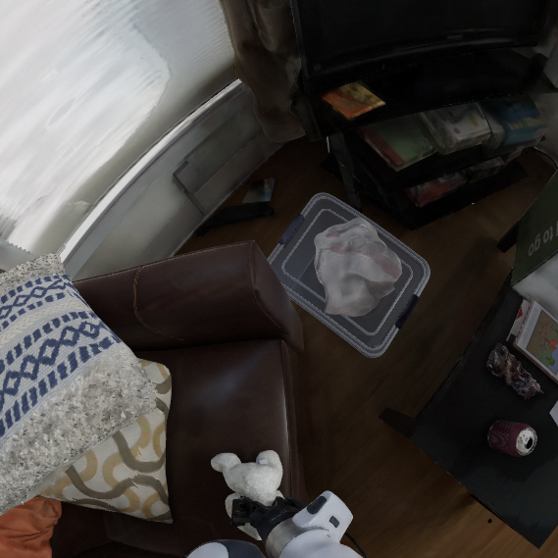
**whether pixel (532, 466) is farther from the viewer than pixel (436, 222)**
No.

**Which is nearer in depth, the white teddy bear at (241, 476) or pixel (179, 459)?**
Comparing the white teddy bear at (241, 476) and pixel (179, 459), the smaller distance from the camera belongs to the white teddy bear at (241, 476).

**From where this photo was taken, how far away is pixel (233, 346)? Round it.**
Along the camera's viewing axis, pixel (233, 346) is 69 cm out.

**How far apart, point to point, are pixel (233, 346) and the white teddy bear at (241, 476)? Round it.**
Straight-line distance, pixel (233, 346) to the white teddy bear at (241, 476): 30 cm.

